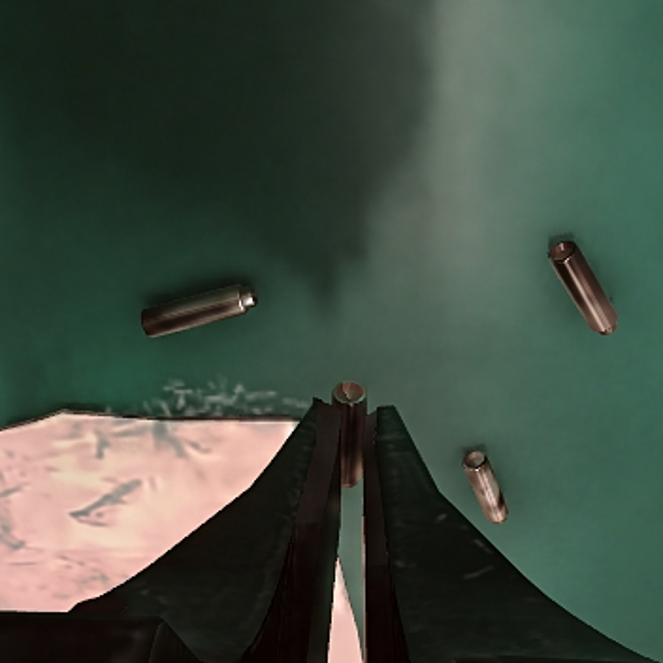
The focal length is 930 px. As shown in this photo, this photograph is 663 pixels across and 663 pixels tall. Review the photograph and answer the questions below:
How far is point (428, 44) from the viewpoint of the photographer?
13.9cm

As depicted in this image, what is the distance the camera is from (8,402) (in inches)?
7.35

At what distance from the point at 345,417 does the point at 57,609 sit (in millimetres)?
127

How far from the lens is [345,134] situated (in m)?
0.148

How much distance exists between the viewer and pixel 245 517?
99mm

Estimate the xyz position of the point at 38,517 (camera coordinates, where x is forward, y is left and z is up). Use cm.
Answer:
(20.8, 6.5, -4.1)

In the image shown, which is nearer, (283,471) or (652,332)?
(283,471)

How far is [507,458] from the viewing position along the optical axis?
7.86 inches

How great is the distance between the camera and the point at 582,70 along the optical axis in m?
0.142

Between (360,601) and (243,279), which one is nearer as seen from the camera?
(243,279)

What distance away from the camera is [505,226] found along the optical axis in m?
0.160

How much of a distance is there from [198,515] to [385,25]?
0.118 m

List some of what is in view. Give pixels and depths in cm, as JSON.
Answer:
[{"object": "small metal cylinder", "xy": [217, 304], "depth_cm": 16.5}]

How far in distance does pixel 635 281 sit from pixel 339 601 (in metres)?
0.112

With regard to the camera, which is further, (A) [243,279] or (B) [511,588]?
(A) [243,279]

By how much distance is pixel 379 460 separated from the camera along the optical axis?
0.386 ft

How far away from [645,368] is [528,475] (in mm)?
37

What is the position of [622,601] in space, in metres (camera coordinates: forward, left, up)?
(0.236, -0.074, -0.069)
